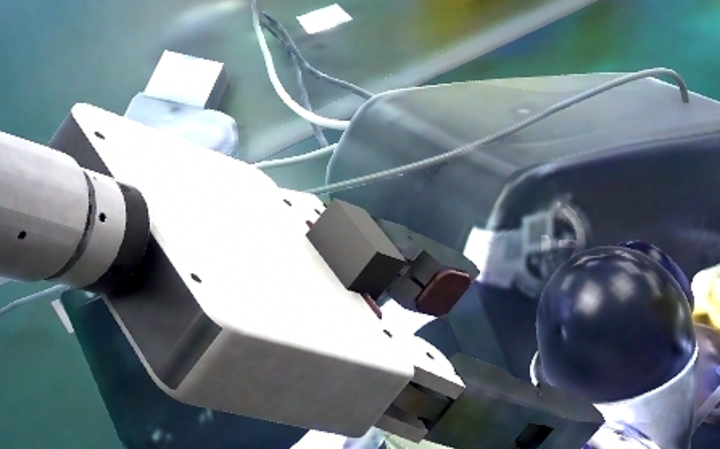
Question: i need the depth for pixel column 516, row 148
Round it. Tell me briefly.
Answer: About 107 centimeters.

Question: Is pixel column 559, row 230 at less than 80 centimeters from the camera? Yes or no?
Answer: no

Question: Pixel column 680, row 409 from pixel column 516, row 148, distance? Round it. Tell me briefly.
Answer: 21 centimeters

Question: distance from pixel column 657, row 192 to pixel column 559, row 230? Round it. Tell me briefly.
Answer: It comes to 8 centimeters.

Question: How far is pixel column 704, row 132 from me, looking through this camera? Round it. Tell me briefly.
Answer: The depth is 111 centimeters.

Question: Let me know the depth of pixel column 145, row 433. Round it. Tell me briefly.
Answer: The depth is 113 centimeters.

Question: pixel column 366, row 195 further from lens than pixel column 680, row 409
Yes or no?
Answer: yes

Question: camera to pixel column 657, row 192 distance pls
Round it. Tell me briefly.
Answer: Estimated at 109 centimeters.

